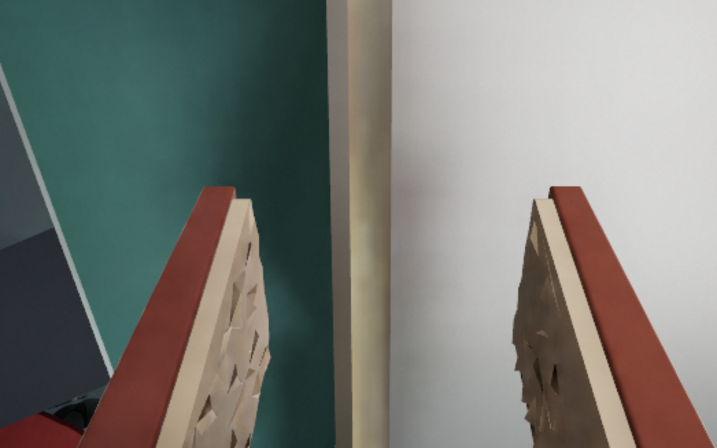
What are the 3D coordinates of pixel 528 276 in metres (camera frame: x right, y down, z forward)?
(0.019, 0.006, 0.081)

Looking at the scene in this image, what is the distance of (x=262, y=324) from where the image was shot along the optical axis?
86mm

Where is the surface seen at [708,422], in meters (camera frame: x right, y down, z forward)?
(0.070, 0.040, 0.142)

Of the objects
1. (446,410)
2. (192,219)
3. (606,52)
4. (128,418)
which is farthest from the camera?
(446,410)

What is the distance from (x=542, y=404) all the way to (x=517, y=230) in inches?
2.27

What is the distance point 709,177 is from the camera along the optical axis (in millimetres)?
125

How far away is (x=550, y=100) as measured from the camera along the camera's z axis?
121 millimetres

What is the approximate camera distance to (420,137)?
0.124m

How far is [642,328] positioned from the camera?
0.202ft

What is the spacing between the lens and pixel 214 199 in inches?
3.12

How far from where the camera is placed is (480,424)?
143mm

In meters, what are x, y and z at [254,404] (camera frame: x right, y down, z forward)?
(-0.012, 0.020, 0.082)

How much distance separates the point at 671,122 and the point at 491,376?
58 mm

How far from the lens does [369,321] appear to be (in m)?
0.091

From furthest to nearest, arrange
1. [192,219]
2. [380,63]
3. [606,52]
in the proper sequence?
[606,52] → [380,63] → [192,219]

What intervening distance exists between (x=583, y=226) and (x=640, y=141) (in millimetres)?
58

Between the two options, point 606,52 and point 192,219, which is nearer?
point 192,219

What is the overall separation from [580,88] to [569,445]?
2.92 inches

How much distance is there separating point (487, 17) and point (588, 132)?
1.05 inches

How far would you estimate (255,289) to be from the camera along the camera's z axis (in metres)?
0.080

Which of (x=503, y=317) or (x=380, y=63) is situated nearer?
(x=380, y=63)

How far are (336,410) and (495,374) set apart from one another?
0.072 metres

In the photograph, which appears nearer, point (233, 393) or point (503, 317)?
point (233, 393)
